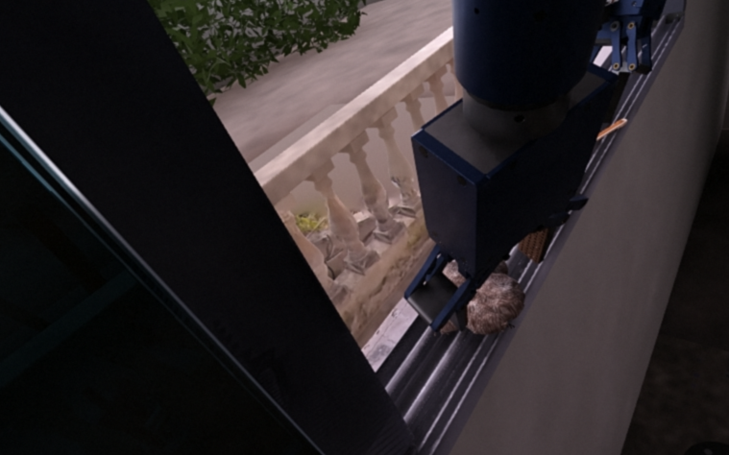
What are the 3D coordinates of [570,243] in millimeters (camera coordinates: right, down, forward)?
(236, 19, 447)

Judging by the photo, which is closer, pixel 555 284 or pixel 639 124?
pixel 555 284

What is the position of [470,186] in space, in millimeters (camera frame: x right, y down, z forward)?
(41, -15, 153)

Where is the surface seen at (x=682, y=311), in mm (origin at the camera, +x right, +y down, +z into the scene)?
(1116, 296, 1341)

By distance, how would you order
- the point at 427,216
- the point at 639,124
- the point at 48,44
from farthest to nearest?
the point at 639,124 → the point at 427,216 → the point at 48,44

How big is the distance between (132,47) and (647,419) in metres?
1.49

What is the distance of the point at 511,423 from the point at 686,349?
48.86 inches

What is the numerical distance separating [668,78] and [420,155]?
0.81m

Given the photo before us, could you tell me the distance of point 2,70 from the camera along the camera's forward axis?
0.387ft

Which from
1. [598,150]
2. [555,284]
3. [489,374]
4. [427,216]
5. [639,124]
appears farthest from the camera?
[639,124]

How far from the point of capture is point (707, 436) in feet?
3.43

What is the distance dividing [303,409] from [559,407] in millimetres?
455

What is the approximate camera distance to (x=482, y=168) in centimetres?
15.2

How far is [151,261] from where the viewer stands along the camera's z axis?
152 millimetres

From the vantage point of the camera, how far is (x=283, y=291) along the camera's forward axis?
196 millimetres

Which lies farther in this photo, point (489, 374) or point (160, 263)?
point (489, 374)

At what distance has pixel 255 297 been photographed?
18.5cm

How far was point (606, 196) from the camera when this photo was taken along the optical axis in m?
0.53

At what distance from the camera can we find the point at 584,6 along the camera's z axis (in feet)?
0.36

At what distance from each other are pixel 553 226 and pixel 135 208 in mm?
231

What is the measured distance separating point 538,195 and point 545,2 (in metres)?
0.10

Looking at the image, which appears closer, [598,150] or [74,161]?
[74,161]

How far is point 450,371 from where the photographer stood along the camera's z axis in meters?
0.35
